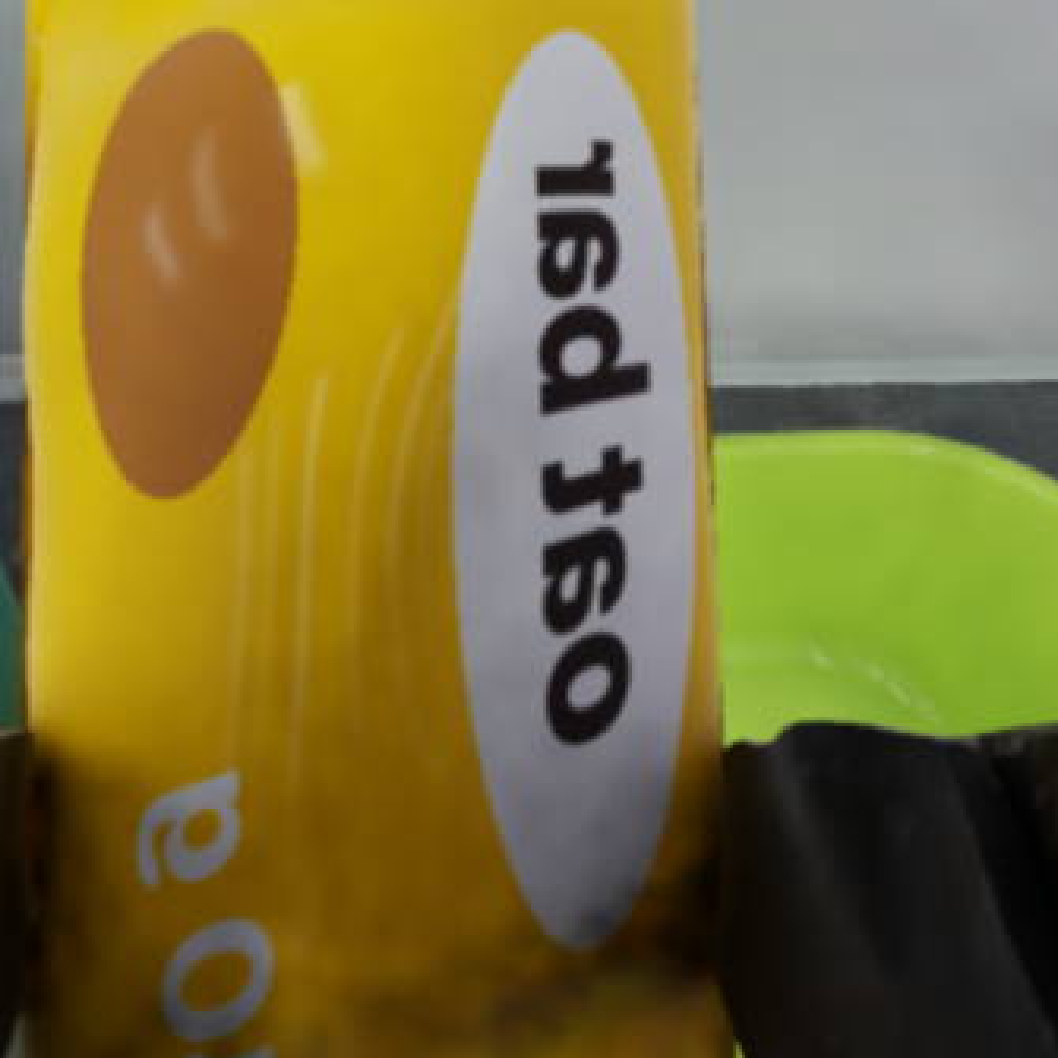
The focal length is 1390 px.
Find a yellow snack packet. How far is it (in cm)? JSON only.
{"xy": [273, 453], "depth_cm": 9.2}
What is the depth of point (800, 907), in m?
0.091
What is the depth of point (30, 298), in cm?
11.1
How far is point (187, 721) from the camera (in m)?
0.093
